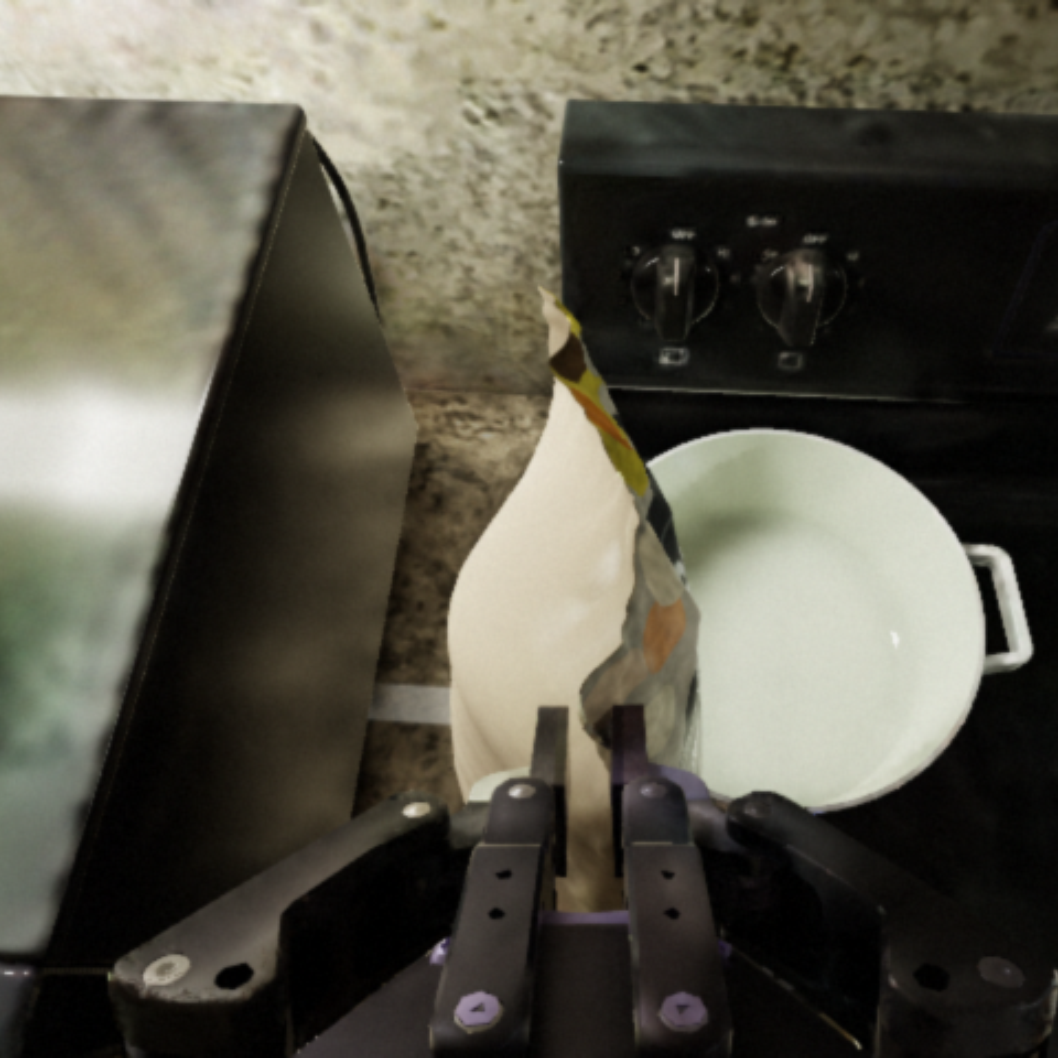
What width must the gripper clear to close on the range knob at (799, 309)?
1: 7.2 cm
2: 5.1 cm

2: 5.1 cm

